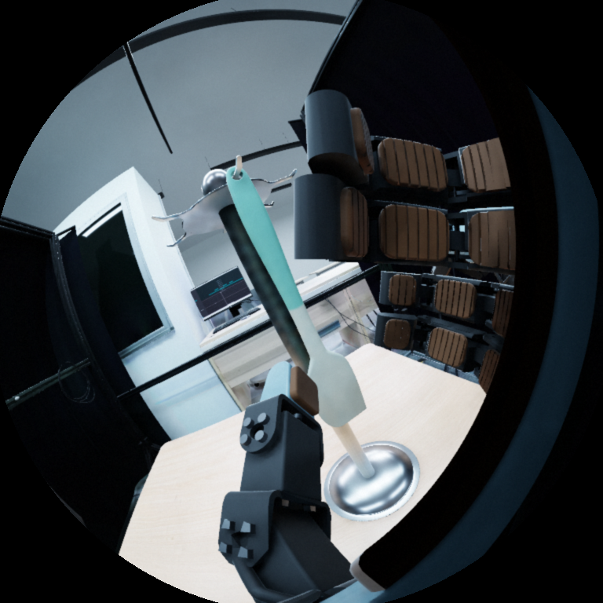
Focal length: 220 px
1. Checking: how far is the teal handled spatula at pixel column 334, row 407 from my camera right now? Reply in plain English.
14.7 centimetres or so.
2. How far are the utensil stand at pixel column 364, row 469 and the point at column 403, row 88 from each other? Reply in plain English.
Somewhere around 144.8 centimetres.
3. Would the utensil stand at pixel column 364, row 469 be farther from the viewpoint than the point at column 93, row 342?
No
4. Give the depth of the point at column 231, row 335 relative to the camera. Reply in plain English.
Its depth is about 143.9 centimetres.
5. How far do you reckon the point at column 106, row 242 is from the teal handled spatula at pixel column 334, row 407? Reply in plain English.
Around 195.2 centimetres, point to point.
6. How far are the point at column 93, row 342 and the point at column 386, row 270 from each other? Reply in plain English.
~205.9 centimetres
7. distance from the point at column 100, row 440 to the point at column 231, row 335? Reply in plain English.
Roughly 140.6 centimetres.
